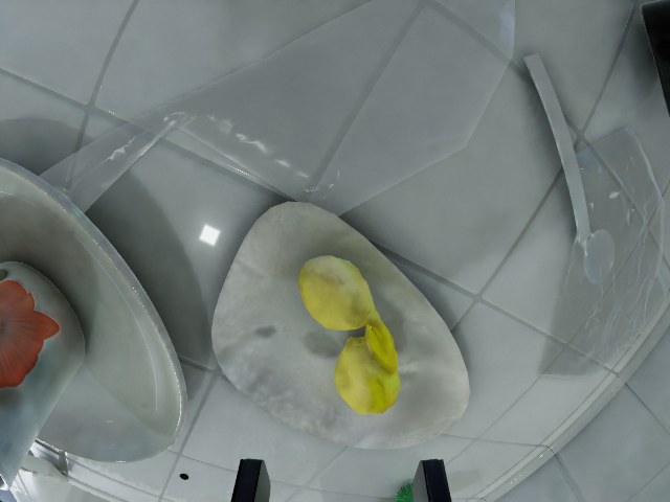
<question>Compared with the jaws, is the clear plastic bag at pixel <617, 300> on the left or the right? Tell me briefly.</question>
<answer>From what I can see, right.</answer>
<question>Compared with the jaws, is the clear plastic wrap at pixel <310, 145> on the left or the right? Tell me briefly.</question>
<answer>From what I can see, left.</answer>
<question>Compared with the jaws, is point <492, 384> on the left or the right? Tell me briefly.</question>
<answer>From what I can see, right.</answer>
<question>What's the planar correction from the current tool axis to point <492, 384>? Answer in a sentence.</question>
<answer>You'd move 113 mm to the right and 67 mm down.</answer>
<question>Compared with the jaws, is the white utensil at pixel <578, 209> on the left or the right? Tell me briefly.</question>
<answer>From what I can see, right.</answer>
